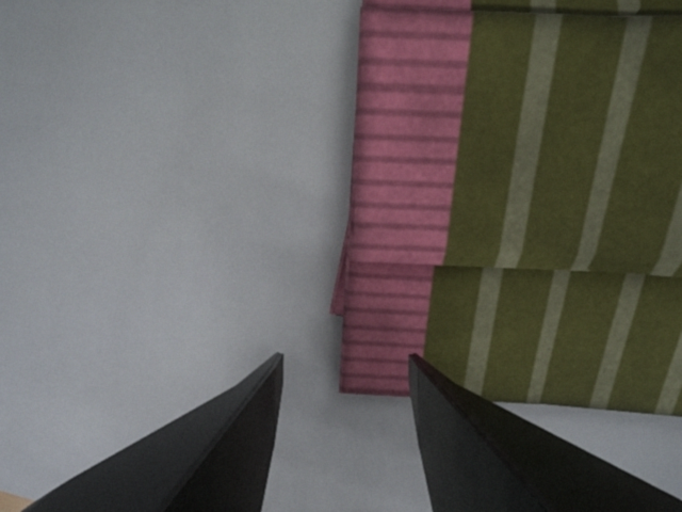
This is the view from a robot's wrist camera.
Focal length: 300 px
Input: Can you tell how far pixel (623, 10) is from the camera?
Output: 9.0 centimeters or so.
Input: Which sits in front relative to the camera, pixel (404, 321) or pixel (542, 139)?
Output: Pixel (542, 139) is nearer.
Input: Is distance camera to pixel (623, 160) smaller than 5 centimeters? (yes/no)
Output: No
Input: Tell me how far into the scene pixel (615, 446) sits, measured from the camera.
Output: I'd estimate 13.8 centimeters.
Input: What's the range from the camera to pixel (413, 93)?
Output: About 9.1 centimeters from the camera.
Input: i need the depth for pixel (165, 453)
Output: 5.1 centimeters from the camera.
